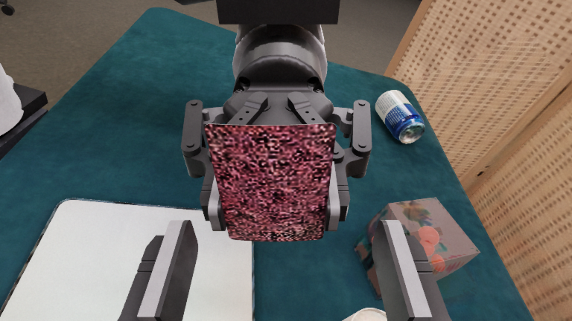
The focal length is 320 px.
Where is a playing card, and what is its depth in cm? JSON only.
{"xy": [290, 158], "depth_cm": 14.9}
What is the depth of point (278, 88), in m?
0.254
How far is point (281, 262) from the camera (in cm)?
40.2
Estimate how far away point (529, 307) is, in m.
0.811
